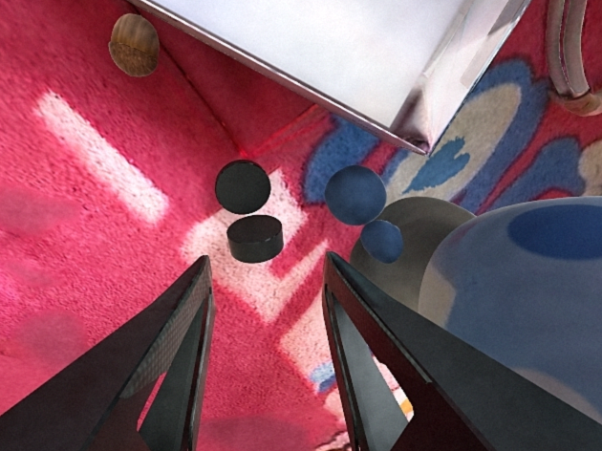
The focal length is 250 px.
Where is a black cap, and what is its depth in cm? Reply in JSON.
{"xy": [254, 232], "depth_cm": 13.6}
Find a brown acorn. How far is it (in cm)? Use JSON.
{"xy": [128, 52], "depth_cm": 9.8}
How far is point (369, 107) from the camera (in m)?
0.14
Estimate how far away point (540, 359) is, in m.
0.06
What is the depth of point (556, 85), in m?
0.15
